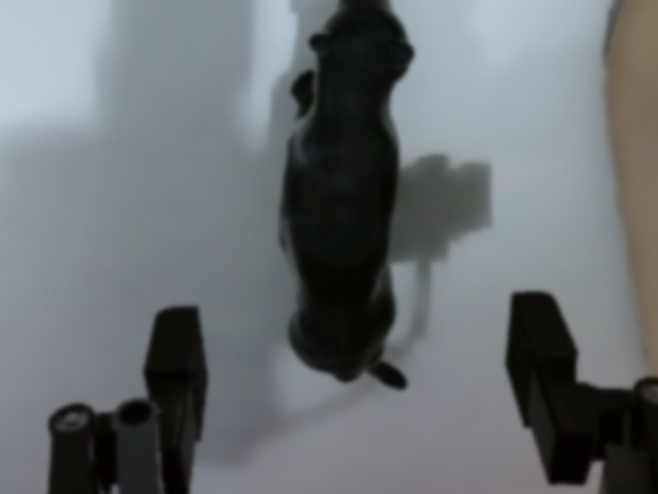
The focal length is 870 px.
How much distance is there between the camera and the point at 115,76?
0.22 m

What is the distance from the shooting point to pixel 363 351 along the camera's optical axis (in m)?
0.19

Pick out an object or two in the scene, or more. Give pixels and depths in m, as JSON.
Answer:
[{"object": "black animal toy", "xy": [345, 206], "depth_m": 0.183}]

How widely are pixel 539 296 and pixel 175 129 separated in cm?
10.6

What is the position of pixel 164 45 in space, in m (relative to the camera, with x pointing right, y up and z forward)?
(-0.041, 0.050, 0.214)

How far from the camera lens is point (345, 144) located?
17.9cm

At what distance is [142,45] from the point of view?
214mm

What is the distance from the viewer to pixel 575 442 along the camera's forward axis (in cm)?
14.1

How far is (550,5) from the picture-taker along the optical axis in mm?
213

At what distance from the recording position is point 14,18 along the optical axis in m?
0.21

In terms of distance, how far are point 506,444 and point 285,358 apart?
0.242 ft

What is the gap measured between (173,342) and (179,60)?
87 millimetres

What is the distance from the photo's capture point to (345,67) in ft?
0.59

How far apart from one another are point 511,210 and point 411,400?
0.07 m

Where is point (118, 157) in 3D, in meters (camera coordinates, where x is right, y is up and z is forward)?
(-0.055, 0.023, 0.226)
